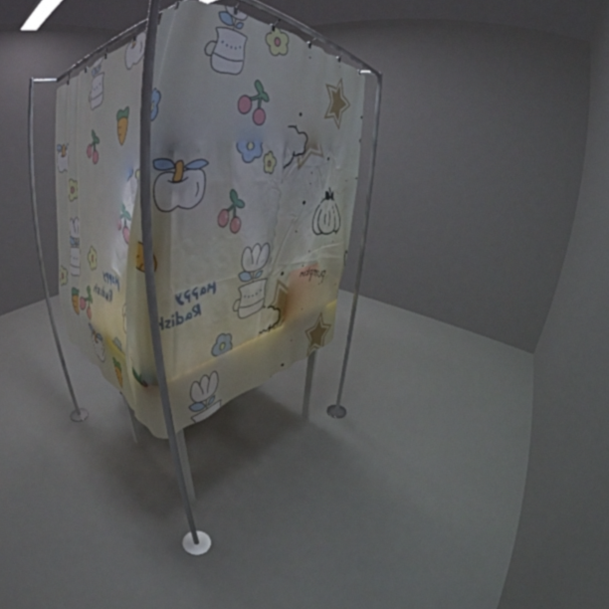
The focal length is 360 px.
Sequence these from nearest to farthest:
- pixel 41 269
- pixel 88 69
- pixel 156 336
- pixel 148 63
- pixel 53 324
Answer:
pixel 148 63, pixel 156 336, pixel 88 69, pixel 41 269, pixel 53 324

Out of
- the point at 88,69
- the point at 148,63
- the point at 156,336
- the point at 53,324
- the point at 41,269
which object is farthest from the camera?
the point at 53,324

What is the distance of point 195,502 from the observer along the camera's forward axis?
4.405 ft

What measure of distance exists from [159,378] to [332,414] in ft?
4.564

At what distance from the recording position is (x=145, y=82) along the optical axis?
0.562 m

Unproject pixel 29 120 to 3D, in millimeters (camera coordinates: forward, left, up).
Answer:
(1106, 1198, 853)

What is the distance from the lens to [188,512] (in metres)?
1.058

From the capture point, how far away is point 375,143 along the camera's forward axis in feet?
4.845

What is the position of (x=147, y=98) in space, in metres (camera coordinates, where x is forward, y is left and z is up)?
(0.577, 0.301, 0.415)

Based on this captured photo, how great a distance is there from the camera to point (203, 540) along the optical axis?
1.176 meters

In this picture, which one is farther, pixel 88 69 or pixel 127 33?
pixel 88 69

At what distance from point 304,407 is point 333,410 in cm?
20.9

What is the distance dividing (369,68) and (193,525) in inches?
76.23

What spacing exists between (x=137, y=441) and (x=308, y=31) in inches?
76.32

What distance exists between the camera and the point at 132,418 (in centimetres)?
156.2

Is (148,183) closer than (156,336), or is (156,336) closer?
(148,183)

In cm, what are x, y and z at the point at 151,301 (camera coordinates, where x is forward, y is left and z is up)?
(74.5, 34.0, 1.2)

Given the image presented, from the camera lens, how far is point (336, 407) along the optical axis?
203.7 cm

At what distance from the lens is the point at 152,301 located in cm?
74.6

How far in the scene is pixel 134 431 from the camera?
1.589 meters

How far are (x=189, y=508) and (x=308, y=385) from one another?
0.980m

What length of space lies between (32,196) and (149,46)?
1174 mm
